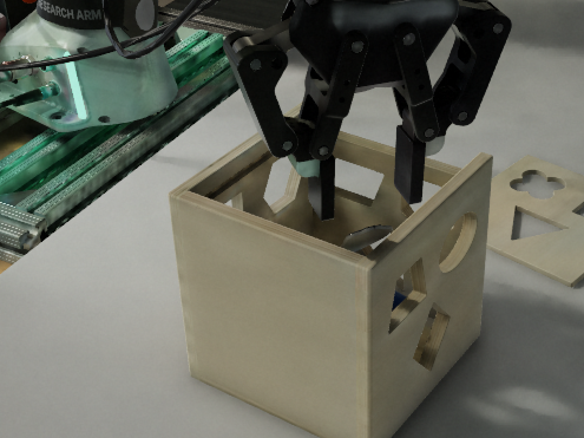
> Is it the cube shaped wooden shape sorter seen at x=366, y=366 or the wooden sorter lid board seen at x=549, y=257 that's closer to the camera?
the cube shaped wooden shape sorter
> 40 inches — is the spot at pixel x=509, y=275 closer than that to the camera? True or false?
true
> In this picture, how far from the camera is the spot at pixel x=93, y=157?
44.4 inches
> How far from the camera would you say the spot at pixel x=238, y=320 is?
25.4 inches
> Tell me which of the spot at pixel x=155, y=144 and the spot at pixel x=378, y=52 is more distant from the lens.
the spot at pixel x=155, y=144
